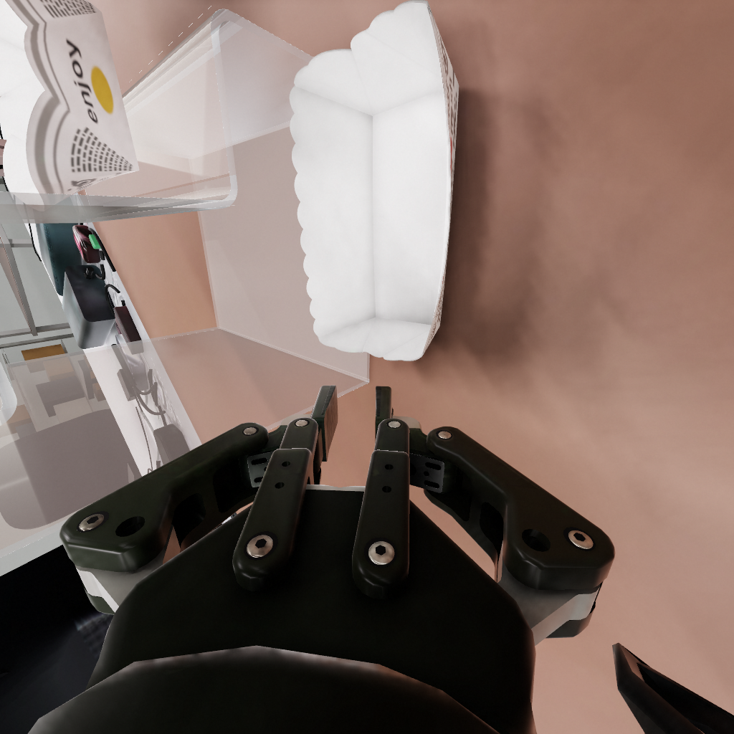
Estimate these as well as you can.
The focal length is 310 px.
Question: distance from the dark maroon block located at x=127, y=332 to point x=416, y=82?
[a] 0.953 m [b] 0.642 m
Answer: b

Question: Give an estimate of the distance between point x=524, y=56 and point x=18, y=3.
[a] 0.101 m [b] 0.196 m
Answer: b

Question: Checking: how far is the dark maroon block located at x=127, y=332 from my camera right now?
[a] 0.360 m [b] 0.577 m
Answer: b

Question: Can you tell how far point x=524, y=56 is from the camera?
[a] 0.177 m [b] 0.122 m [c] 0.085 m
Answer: b

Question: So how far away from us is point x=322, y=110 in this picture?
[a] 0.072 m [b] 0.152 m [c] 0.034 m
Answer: b

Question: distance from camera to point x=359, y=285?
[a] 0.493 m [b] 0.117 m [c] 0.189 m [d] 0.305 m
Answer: c

